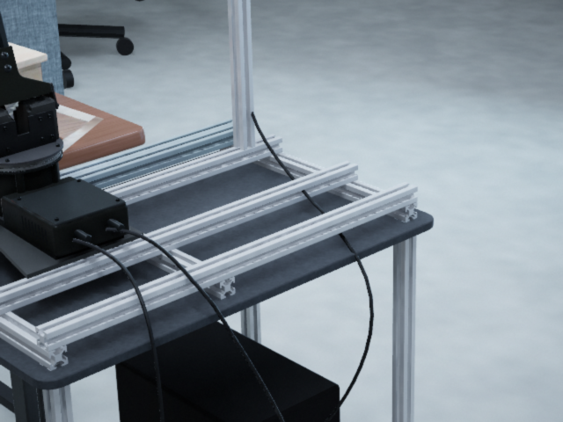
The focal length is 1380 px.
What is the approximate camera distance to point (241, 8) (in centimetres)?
165.7

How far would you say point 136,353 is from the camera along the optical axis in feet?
4.43

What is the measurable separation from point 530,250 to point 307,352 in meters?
0.68

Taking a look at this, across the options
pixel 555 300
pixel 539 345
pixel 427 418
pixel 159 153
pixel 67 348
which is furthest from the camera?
pixel 555 300

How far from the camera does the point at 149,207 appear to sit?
65.73 inches

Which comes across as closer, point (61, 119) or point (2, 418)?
point (61, 119)

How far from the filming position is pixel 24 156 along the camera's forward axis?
1.50 metres

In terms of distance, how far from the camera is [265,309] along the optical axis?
9.436ft

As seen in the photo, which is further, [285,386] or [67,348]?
[285,386]

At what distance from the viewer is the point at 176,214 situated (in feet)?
5.40

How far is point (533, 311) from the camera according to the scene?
9.296 feet

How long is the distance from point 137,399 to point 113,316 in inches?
15.49

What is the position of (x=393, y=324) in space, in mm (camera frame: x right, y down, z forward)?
(136, 138, 1675)

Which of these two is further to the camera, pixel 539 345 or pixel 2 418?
pixel 539 345

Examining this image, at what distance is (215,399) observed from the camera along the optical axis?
5.375 feet

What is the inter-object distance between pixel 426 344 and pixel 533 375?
231 millimetres

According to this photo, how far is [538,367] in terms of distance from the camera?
2.62 meters

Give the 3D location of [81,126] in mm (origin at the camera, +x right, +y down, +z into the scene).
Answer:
(-274, -116, 1890)

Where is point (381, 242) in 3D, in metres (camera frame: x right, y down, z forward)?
(0.113, 0.035, 1.559)

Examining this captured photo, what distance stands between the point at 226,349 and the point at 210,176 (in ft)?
0.74

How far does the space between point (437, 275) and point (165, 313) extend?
65.06 inches

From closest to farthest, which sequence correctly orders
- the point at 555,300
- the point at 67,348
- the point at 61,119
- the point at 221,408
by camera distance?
1. the point at 67,348
2. the point at 221,408
3. the point at 61,119
4. the point at 555,300

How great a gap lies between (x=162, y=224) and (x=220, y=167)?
133 mm
